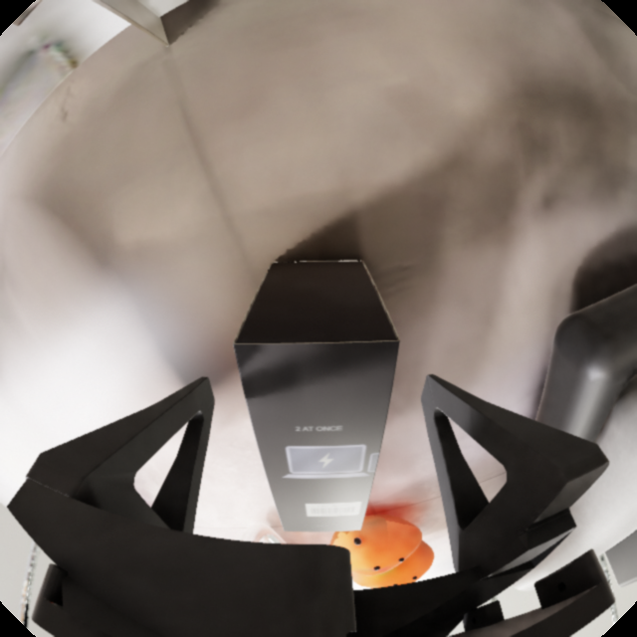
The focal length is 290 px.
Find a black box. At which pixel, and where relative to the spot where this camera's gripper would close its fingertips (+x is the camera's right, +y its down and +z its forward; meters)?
(337,341), offset (0.007, -0.021, -0.014)

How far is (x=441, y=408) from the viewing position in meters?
0.098

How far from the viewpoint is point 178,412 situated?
0.274ft

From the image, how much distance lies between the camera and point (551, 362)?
169 mm

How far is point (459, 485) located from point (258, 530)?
14.02 inches

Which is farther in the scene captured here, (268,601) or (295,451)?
(295,451)

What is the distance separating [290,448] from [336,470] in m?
0.030

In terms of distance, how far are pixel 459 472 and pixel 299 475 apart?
0.282ft

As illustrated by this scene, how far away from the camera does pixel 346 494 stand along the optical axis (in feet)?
0.500

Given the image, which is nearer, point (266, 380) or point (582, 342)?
point (266, 380)

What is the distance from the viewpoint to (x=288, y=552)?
0.109ft

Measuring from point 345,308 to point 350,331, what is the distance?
0.020 meters

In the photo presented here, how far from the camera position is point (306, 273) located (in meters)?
0.167

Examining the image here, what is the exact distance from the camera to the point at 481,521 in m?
0.063

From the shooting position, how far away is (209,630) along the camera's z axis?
2.1 centimetres

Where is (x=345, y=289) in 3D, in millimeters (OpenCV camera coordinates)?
(14, -15, 144)

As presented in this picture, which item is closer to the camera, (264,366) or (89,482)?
(89,482)

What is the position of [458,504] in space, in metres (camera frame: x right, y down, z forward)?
(0.049, 0.065, 0.080)
